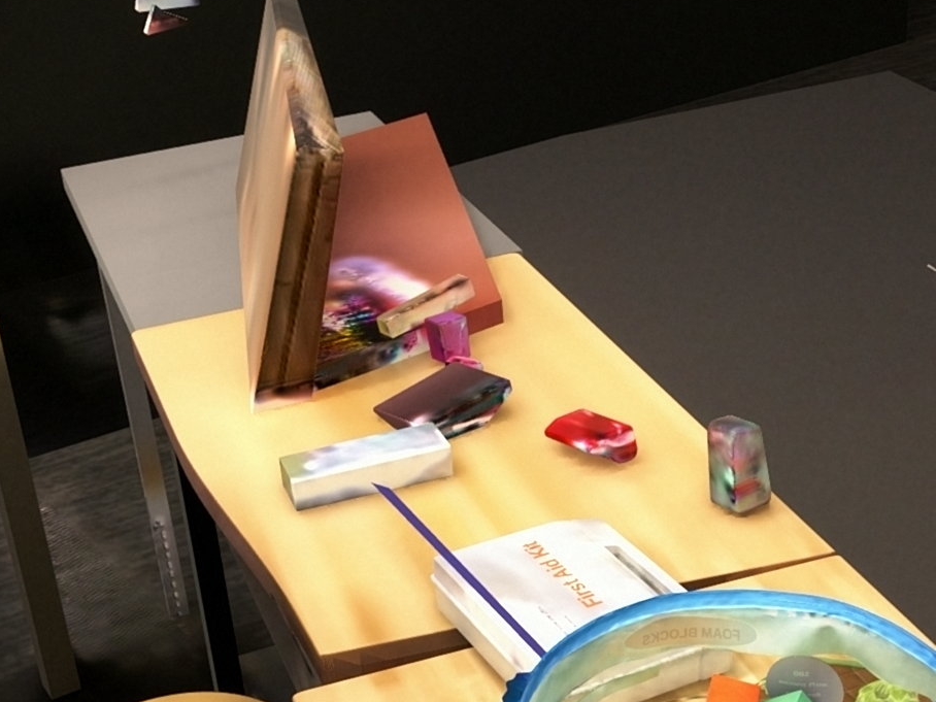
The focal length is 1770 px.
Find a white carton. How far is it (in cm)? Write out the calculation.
Location: (420, 443)
Edge pixels: (283, 485), (450, 447)
Size in the image = √((450 - 283)² + (485 - 447)²) = 171 px
True size ≈ 20.0 cm
Depth = focal length · true size / size in the image = 1770 · 20.0 / 171 = 207.0 cm
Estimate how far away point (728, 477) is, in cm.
192.2
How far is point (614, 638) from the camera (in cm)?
128.5
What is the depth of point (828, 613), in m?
1.25
